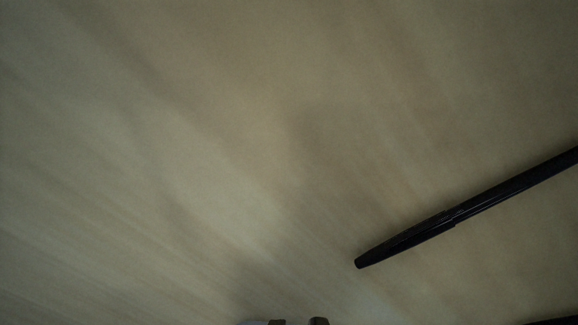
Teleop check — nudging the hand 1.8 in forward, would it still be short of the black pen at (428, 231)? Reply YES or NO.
YES
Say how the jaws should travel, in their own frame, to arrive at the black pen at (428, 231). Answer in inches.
right: 2.8, down: 1.1 and forward: 3.3
